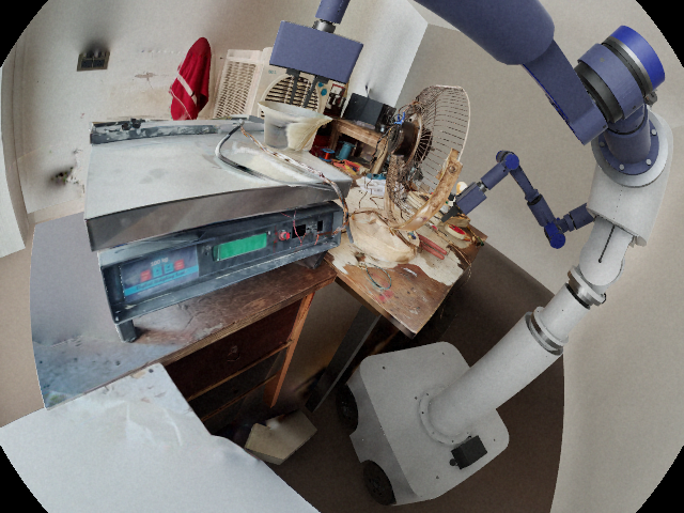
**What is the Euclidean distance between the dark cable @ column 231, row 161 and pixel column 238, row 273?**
The distance from the dark cable @ column 231, row 161 to pixel column 238, row 273 is 16.1 centimeters.

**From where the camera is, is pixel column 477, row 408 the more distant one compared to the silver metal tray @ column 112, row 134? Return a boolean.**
True

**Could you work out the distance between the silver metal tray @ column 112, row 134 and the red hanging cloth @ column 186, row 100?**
The estimated distance from the red hanging cloth @ column 186, row 100 to the silver metal tray @ column 112, row 134 is 176.0 centimeters.

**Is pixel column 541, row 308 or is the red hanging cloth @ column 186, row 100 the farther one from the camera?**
Comparing pixel column 541, row 308 with the red hanging cloth @ column 186, row 100, the object at greater depth is the red hanging cloth @ column 186, row 100.

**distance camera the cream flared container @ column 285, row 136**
Measured from the camera, the cream flared container @ column 285, row 136 is 46.1 centimeters away.

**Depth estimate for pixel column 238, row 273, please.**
Judging by eye, pixel column 238, row 273 is 37.3 centimeters from the camera.

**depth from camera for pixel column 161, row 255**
Measured from the camera, pixel column 161, row 255 is 27.8 centimeters away.

